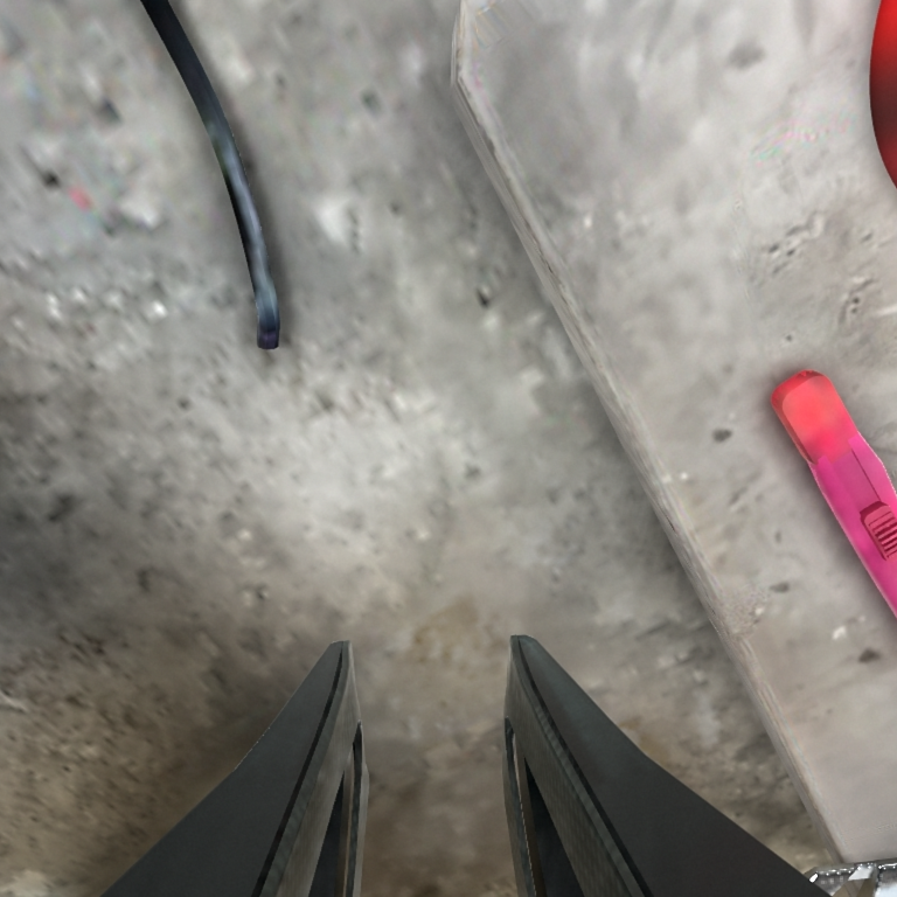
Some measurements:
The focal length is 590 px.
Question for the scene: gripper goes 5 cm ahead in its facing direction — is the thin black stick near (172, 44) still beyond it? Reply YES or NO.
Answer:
YES.
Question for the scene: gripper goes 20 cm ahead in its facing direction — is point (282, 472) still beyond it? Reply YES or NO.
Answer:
NO.
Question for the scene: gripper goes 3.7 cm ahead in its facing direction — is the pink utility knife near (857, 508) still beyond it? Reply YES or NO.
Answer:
YES.
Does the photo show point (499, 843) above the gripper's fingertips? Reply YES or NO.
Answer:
NO.
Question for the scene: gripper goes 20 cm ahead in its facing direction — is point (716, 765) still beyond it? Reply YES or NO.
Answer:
NO.
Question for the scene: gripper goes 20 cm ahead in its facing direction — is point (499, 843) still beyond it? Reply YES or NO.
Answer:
NO.
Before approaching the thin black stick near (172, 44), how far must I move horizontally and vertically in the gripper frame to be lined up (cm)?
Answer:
Left by 6 cm, up by 10 cm.
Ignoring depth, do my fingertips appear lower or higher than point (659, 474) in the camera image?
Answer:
Lower.
